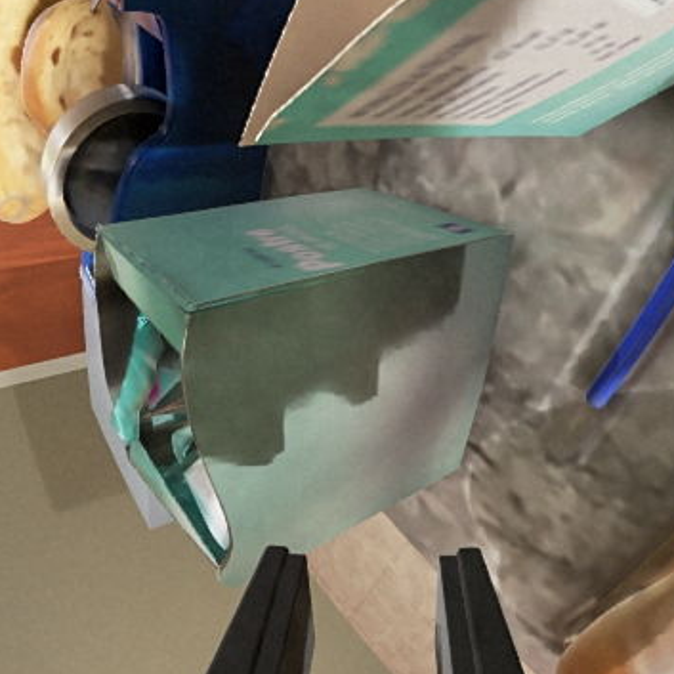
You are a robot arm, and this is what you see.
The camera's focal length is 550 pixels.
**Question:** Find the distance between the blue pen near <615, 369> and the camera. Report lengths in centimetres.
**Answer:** 16.4

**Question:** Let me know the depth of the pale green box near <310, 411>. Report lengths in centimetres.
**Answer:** 14.9

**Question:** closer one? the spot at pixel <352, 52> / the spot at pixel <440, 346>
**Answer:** spot at pixel <352, 52>

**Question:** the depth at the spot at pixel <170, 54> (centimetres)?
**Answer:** 23.3

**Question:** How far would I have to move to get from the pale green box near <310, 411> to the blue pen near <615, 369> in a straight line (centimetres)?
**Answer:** 9.8

